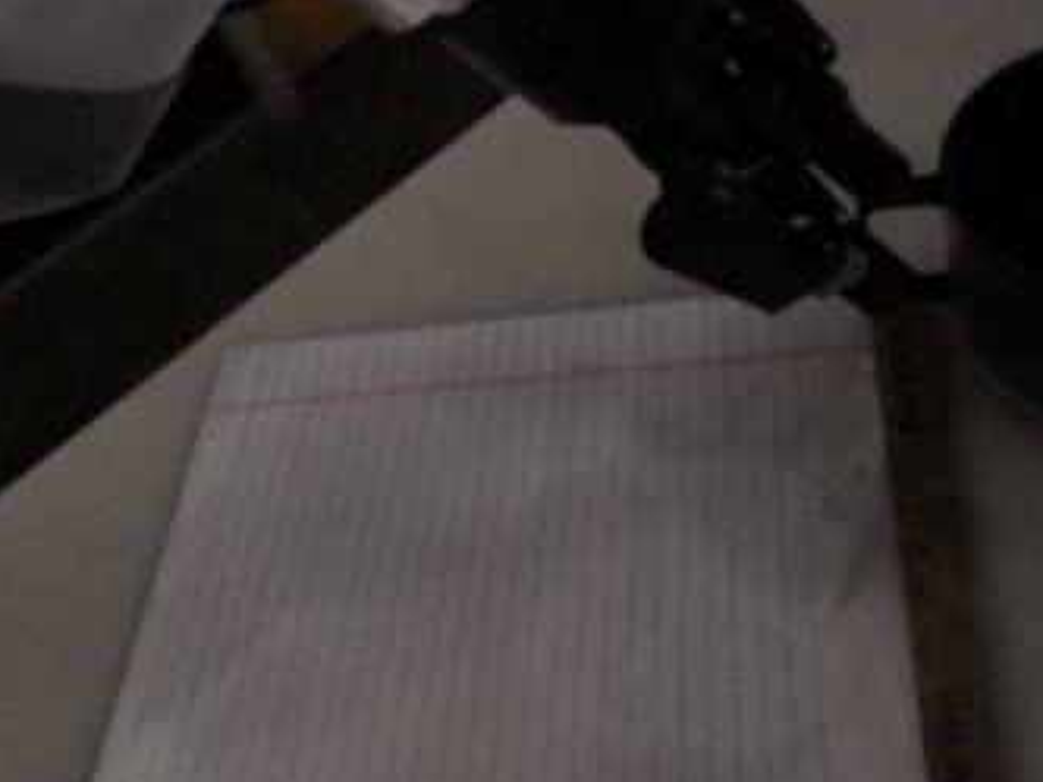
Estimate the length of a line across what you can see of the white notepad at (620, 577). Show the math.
Actual size ~ 29.6 cm
Opposite edges: (154, 587), (970, 571)
Apparent size = sqrt((970 - 154)**2 + (587 - 571)**2) = 816 px
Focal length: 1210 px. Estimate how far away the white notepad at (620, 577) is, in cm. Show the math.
Depth = focal length * actual size / apparent size = 1210 * 29.6 / 816 = 43.9 cm
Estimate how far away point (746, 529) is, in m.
0.424
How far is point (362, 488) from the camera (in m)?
0.469
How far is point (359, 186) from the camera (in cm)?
226.0
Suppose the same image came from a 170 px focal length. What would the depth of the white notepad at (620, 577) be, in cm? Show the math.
Depth = focal length * actual size / apparent size = 170 * 29.6 / 816 = 6.2 cm
